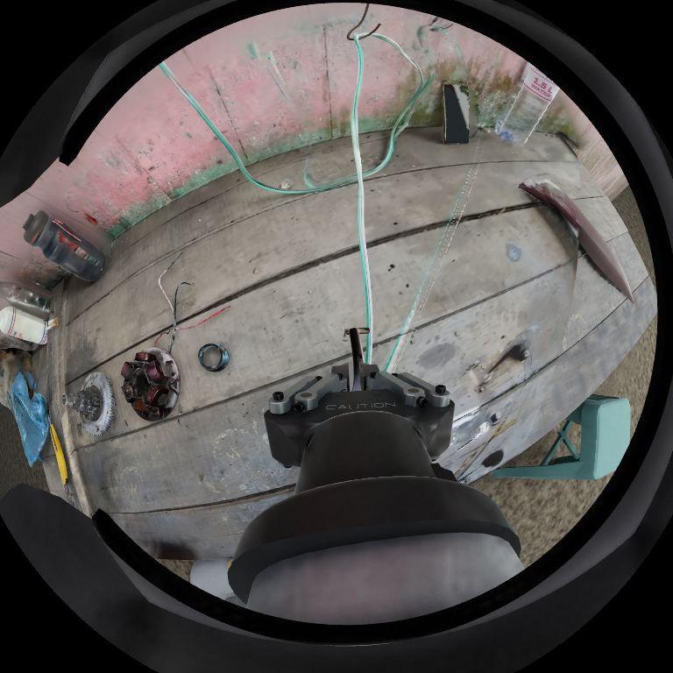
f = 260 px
- The dark motor stator at pixel column 150, row 388 — depth, in cm?
- around 30.2 cm
- point column 258, row 86 further than 10 cm from cam
- yep
- Based on this photo, what's the distance between the maroon pointed slab at pixel column 596, row 247 and the dark motor stator at pixel column 150, row 388, in cm?
- around 85.6 cm
- I'm wondering how far the phone at pixel column 456, row 132 is from the bent metal rod at pixel column 356, row 354. I need it in cm.
- around 57.0 cm
- From where this photo was taken, how far away is the wooden board at pixel column 56, row 383, in cm?
- around 33.1 cm
